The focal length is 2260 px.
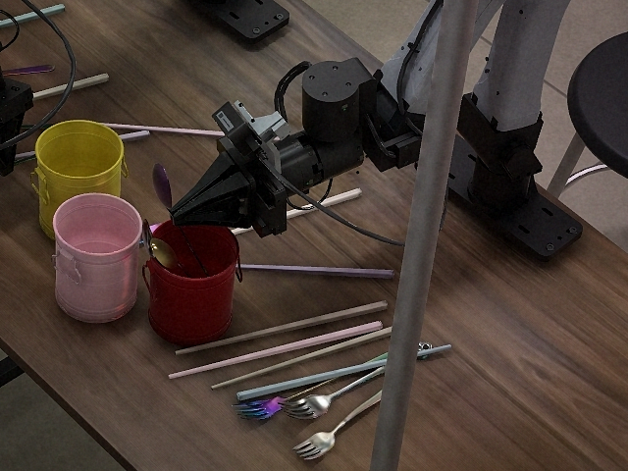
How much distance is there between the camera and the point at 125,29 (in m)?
2.683

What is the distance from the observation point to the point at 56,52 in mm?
2647

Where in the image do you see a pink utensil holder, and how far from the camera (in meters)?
[92, 287], 2.327 meters

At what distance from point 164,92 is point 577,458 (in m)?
0.670

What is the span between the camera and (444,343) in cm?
238.8

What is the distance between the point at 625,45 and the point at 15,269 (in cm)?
109.7

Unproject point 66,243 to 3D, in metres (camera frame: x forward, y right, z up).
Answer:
(2.293, -0.251, -0.008)

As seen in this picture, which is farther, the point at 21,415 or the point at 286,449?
the point at 21,415

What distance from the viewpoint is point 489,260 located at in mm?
2475

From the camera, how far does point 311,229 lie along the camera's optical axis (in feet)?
8.156

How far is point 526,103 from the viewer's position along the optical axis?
2.369 metres

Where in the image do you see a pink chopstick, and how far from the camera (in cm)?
[364,327], 238.5 cm

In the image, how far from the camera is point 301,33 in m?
2.703

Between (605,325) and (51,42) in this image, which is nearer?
(605,325)

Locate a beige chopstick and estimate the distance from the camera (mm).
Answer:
(309,322), 2385 mm

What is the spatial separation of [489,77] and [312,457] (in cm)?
44.2

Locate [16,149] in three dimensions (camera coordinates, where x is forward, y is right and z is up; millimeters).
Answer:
(2534, -334, 96)

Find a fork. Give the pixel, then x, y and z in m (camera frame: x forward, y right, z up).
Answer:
[321, 438], at (2.286, 0.007, -0.205)

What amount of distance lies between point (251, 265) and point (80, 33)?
1.365 feet

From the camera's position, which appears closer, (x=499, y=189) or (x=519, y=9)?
(x=519, y=9)

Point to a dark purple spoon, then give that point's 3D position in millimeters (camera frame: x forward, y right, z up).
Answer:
(166, 199), at (2190, -143, 35)

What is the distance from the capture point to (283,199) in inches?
87.72

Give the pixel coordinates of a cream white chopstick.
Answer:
[337,197]
